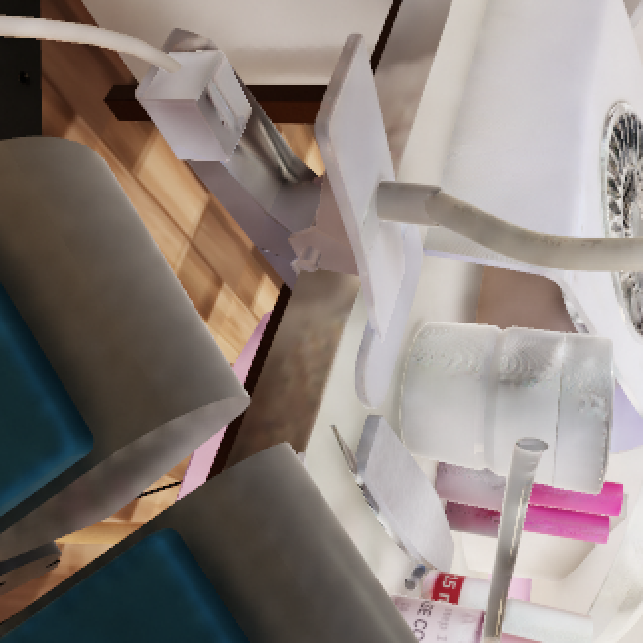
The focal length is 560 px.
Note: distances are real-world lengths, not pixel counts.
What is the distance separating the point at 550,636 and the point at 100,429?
0.820 feet

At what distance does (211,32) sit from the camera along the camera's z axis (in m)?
1.031

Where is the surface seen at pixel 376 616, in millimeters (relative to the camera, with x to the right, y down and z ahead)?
(5, 24, 42)

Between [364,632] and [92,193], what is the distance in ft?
0.132

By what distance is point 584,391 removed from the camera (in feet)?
0.523

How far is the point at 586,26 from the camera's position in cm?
23.5

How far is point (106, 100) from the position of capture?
1115 mm

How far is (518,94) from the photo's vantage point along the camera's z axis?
22.3 cm

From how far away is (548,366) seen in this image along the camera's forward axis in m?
0.168

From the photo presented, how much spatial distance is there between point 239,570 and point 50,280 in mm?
25

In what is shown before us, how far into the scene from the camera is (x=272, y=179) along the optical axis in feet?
0.472

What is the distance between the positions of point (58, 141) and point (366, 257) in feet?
0.274

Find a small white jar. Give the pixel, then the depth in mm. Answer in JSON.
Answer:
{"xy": [489, 393], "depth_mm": 172}

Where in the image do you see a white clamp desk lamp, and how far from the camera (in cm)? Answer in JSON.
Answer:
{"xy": [385, 251], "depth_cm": 14.6}

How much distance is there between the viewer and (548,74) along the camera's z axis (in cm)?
22.5

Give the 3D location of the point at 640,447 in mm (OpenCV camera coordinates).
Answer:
(181, 73, 280)
